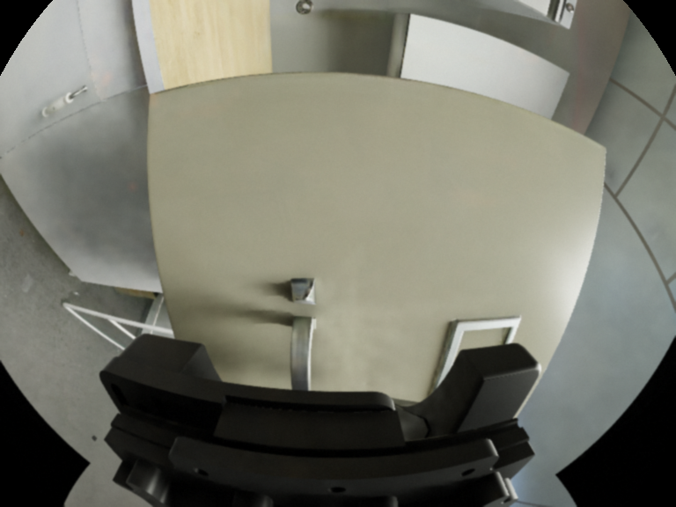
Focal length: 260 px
What distance is there between the point at (84, 273) and the point at (271, 358) (cm)?
=> Looks like 104 centimetres.
So how much further back is the point at (271, 358) than the point at (470, 169), then (cm)?
=> The point at (271, 358) is 3 centimetres farther back.
Could you check which is nearer to the camera, the point at (208, 289) or the point at (383, 480)?
=> It's the point at (383, 480).
What's the depth of the point at (540, 236) in this frame (cm)?
=> About 13 centimetres.
Of the point at (84, 273) and the point at (549, 135), which has the smaller depth?
=> The nearer one is the point at (549, 135).
what is distance between the point at (208, 289) and the point at (540, 236)
Give it in cm.
=> Somewhere around 20 centimetres.
